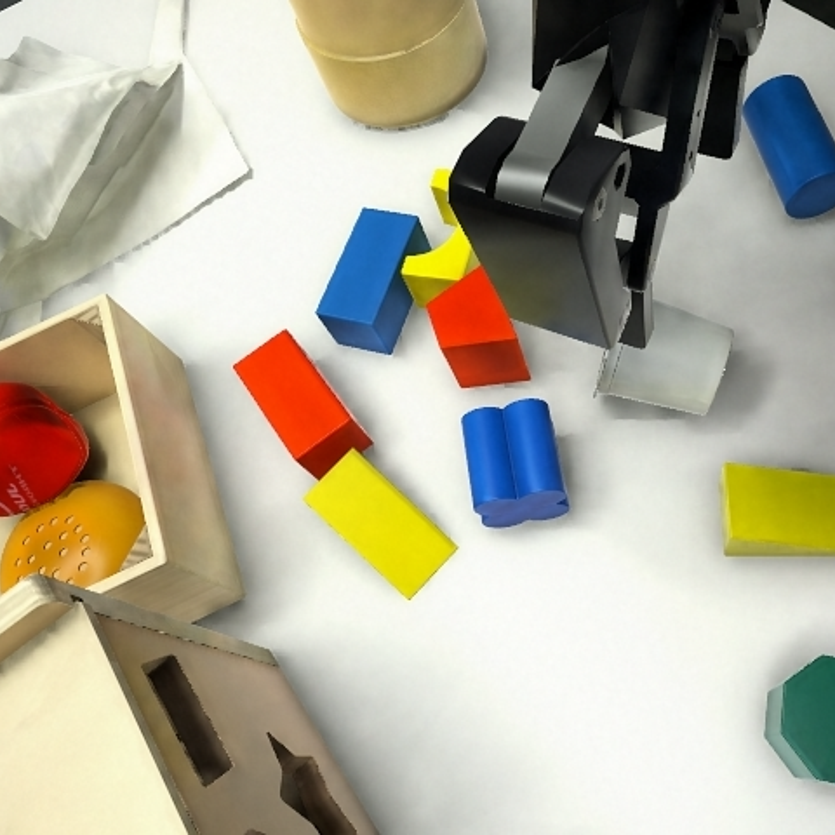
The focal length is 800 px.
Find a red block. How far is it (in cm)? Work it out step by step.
Pixel: (496, 359)
Endpoints: (451, 285), (500, 384)
Size in pixels = sqrt((500 - 451)^2 + (384 - 285)^2) = 110 px
Physical size: about 5.0 cm
Distance = focal length * physical size / size in pixels = 800 * 5.0 / 110 = 36.4 cm
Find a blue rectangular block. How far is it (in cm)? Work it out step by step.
Pixel: (347, 310)
Endpoints: (348, 345), (402, 214)
Size in pixels = sqrt((402 - 348)^2 + (345 - 214)^2) = 142 px
Physical size: about 6.6 cm
Distance = focal length * physical size / size in pixels = 800 * 6.6 / 142 = 37.2 cm
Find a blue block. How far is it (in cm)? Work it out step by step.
Pixel: (526, 437)
Endpoints: (501, 409), (524, 521)
Size in pixels = sqrt((524 - 501)^2 + (521 - 409)^2) = 114 px
Physical size: about 4.7 cm
Distance = focal length * physical size / size in pixels = 800 * 4.7 / 114 = 33.0 cm
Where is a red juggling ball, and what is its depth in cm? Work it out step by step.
Pixel: (39, 446)
Endpoints: (9, 382), (9, 516)
Size in pixels = 516 - 382 = 134 px
Physical size: about 5.8 cm
Distance = focal length * physical size / size in pixels = 800 * 5.8 / 134 = 34.6 cm
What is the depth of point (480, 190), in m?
0.141
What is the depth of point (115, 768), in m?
0.191
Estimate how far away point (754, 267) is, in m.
0.361
